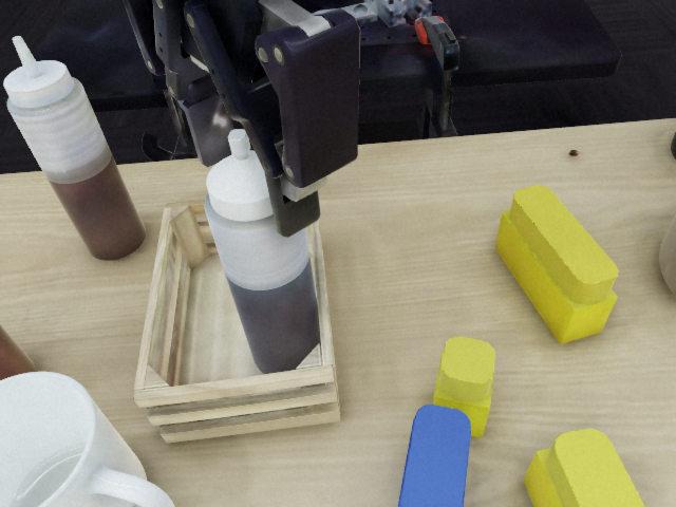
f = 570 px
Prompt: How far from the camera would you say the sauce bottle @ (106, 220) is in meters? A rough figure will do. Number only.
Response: 0.43

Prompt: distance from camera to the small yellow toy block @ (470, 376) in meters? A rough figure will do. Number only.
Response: 0.30

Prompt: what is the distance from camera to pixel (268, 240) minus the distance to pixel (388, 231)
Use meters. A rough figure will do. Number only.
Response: -0.19

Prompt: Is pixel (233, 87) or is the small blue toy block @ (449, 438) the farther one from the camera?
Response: small blue toy block @ (449, 438)

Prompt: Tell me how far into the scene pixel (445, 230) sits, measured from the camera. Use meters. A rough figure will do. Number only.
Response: 0.46

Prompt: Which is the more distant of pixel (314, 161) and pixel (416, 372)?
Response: pixel (416, 372)

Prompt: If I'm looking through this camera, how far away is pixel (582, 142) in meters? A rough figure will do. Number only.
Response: 0.52

